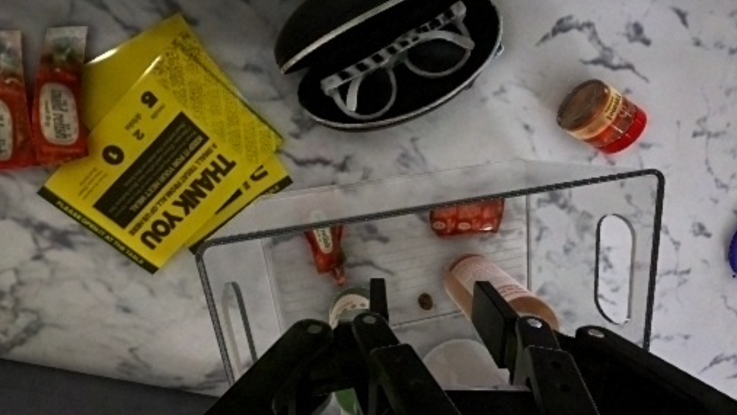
Q1. What's the distance between the yellow envelope near 178,120 and the glasses near 366,83? Round it.
A1. 0.14 m

Q2. I want to know how far the spot at pixel 61,149 is from the yellow packet near 98,85. Round it.
A2. 0.05 m

Q3. distance camera the glasses near 366,83
Round it.
A3. 0.26 m

Q4. Depth to the yellow envelope near 178,120, please. Round it.
A4. 0.26 m

Q5. Tell me the distance from the camera to the yellow packet near 98,85. Round it.
A5. 0.25 m

Q6. Estimate depth: the red sachet near 69,144. Round it.
A6. 0.25 m

Q7. What depth would a depth sensor at the camera report for the small container near 590,121? Round it.
A7. 0.27 m

Q8. If I'm looking through this camera, how far away is the spot at pixel 726,358? Round it.
A8. 0.40 m

